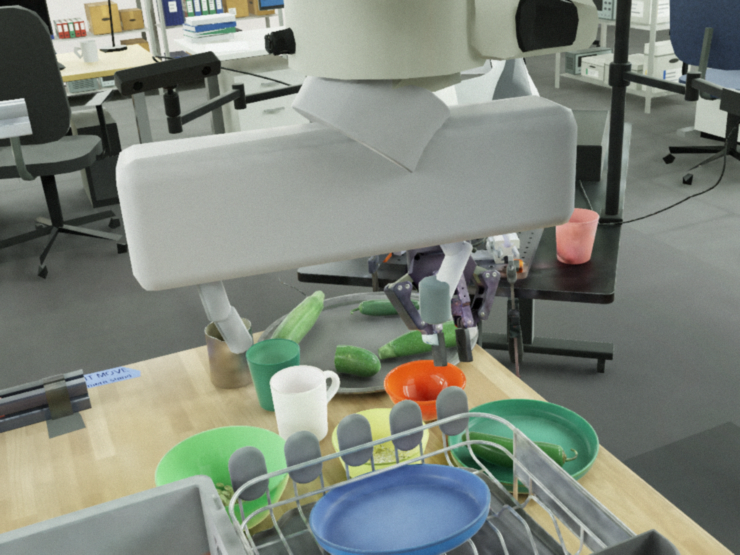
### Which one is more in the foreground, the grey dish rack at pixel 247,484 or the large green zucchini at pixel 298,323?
The grey dish rack

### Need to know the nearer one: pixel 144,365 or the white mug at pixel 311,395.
The white mug at pixel 311,395

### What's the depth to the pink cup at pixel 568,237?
1.58 m

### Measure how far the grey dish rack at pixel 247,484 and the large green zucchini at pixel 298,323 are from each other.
0.51 m

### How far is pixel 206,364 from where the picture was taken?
1.35 m

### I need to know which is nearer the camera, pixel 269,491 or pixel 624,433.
Pixel 269,491

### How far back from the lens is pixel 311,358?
1.34 m

